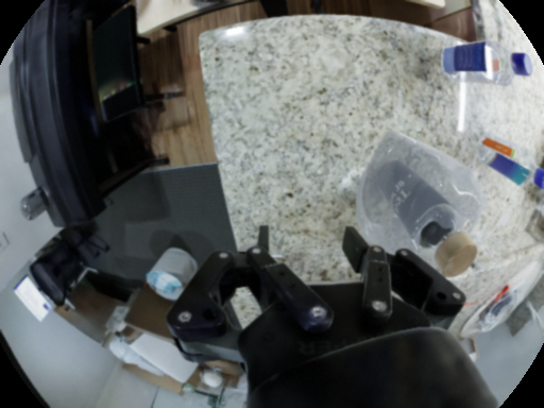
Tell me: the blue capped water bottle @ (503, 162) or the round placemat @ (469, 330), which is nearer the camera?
blue capped water bottle
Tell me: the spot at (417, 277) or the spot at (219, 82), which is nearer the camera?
spot at (417, 277)
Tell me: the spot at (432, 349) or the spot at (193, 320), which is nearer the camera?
spot at (432, 349)
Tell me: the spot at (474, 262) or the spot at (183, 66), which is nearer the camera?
spot at (474, 262)
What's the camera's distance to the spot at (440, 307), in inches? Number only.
2.7
